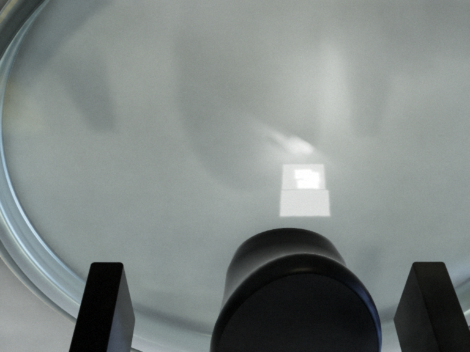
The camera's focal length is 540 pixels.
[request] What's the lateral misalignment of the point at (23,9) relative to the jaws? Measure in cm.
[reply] 5.0 centimeters to the left
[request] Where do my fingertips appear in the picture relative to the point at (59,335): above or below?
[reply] above
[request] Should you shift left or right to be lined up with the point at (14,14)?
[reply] left
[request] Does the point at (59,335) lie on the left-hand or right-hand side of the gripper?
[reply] left
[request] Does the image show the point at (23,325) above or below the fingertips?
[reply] below
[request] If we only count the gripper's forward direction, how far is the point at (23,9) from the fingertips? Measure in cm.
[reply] 2.5 centimeters
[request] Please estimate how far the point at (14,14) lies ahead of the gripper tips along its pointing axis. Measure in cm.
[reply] 2.5 centimeters
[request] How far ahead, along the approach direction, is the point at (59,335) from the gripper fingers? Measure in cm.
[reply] 3.6 centimeters
